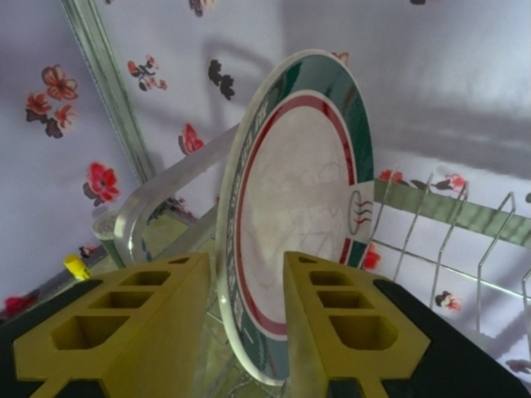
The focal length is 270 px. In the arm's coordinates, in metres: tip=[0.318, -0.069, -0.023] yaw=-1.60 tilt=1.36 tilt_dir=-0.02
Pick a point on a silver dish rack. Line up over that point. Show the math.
Silver dish rack: at (405, 197)
Going straight down, the gripper lands at: (257, 337)
Offset right in the image ≈ 0.145 m
Offset up in the image ≈ 0.150 m
Image right, in the arm's axes = (cos(yaw), sin(yaw)) = (cos(-1.60), sin(-1.60)) = (-0.029, -1.000)
Image up, in the arm's axes = (-sin(yaw), cos(yaw)) = (1.000, -0.029)
Move = offset right · image right + offset up · image up = 0.145 · (-0.029, -1.000) + 0.150 · (1.000, -0.029) = (0.146, -0.149) m
New position = tip + move = (0.318, -0.069) + (0.146, -0.149) = (0.464, -0.218) m
Distance to move = √(0.146² + (-0.149)²) = 0.209 m
Lined up to begin with (within 0.02 m)? 0.209 ≥ 0.02, so no
